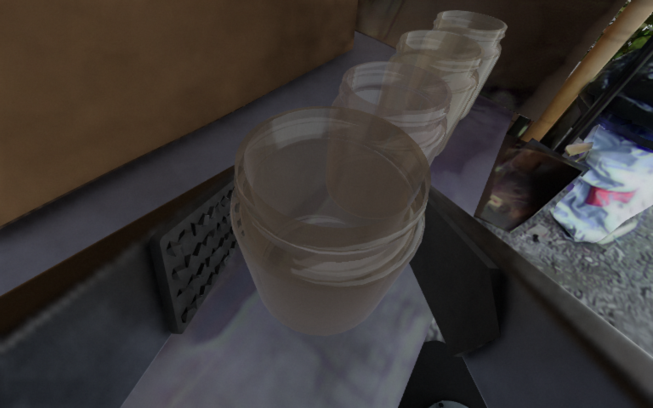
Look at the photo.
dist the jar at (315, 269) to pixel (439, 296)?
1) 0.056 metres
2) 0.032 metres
2
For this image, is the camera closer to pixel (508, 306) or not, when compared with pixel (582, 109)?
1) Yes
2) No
1
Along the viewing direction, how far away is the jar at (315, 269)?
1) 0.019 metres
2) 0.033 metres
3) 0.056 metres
3
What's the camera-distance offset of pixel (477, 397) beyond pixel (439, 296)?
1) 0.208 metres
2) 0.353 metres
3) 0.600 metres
3
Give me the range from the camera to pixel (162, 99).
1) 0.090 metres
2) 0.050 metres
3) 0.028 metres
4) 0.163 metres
4
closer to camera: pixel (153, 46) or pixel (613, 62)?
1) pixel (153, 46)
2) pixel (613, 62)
1
